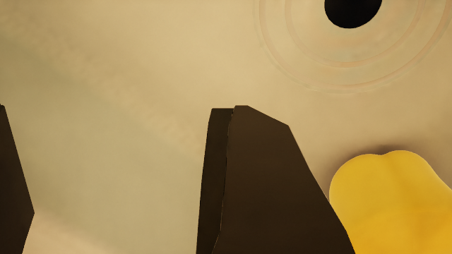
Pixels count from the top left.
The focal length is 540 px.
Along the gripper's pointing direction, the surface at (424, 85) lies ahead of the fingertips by 9 cm.
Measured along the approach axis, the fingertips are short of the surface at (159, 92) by 9 cm.
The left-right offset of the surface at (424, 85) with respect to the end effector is 8 cm to the right.
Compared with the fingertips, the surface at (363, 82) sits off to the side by 6 cm to the right.
